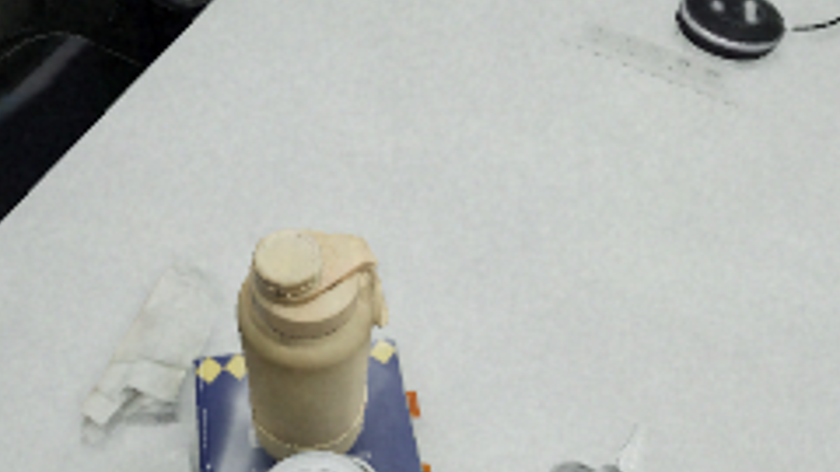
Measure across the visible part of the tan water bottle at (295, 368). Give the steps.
Actual size ≈ 8.0 cm
Endpoints: (245, 368), (366, 368)
Apparent size = 366 − 245 = 121 px
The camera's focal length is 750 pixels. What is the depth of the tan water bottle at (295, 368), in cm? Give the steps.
Distance from the camera = focal length × actual size / apparent size = 750 × 8.0 / 121 = 49.6 cm
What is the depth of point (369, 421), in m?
0.65
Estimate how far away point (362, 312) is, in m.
0.47
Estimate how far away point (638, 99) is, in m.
0.96
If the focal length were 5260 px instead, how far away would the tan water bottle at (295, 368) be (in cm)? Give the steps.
Distance from the camera = focal length × actual size / apparent size = 5260 × 8.0 / 121 = 347.8 cm
